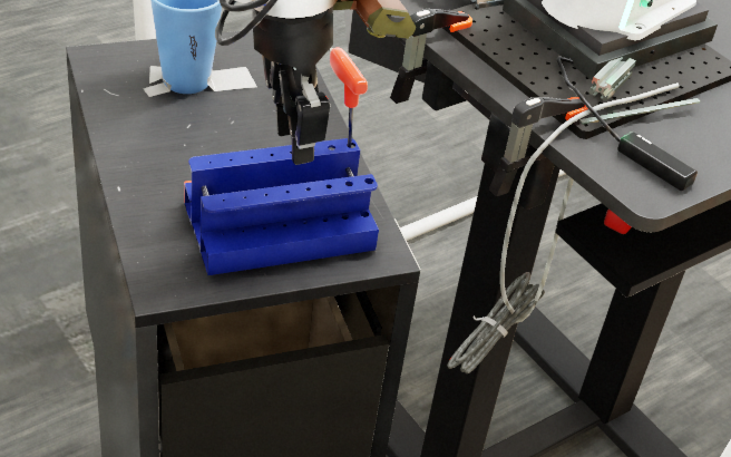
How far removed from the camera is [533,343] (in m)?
2.504

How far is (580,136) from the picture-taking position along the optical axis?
1493mm

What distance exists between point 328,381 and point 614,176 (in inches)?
16.86

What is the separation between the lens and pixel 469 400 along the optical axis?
6.424 feet

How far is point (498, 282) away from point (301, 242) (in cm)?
58.1

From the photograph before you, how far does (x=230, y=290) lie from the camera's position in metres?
1.241

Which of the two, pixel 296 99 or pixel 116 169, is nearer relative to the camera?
pixel 296 99

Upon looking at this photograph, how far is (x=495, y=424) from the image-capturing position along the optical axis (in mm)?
2376

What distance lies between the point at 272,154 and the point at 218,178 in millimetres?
65

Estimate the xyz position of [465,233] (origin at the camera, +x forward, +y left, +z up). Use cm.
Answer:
(279.6, -23.5, -1.2)

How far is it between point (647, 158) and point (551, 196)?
0.274 meters

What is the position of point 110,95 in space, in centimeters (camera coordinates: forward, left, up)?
(147.1, 31.6, 16.5)

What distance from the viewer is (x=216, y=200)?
1225 mm

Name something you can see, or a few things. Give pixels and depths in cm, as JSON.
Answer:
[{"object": "small cable hub", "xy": [635, 151], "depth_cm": 145.7}, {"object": "blue wrench holder", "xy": [232, 225], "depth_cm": 126.4}, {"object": "large blue cup", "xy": [184, 21], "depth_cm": 140.1}, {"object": "red wrench", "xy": [354, 87], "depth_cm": 124.6}]

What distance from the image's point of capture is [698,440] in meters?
2.398

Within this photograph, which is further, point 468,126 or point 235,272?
point 468,126

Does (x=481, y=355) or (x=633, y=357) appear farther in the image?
(x=633, y=357)

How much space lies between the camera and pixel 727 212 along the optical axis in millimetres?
1668
